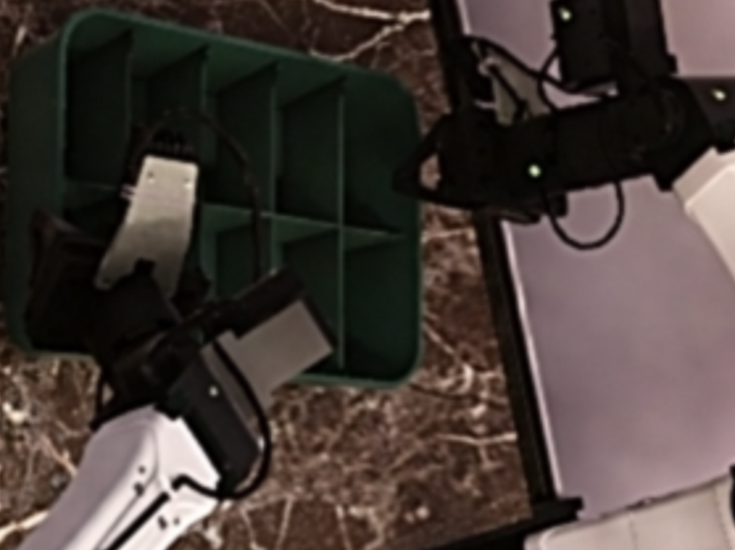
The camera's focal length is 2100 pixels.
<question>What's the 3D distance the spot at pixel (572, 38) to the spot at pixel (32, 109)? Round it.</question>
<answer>1 ft</answer>
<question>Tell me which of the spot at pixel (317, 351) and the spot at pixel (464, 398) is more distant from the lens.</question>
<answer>the spot at pixel (464, 398)</answer>
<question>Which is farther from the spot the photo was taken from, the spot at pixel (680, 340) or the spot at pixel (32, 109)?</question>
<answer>the spot at pixel (680, 340)</answer>
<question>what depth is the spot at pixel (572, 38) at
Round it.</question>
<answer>5 ft</answer>
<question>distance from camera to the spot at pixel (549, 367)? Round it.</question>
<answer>6 ft</answer>
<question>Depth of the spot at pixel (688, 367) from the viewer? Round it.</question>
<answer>5 ft</answer>
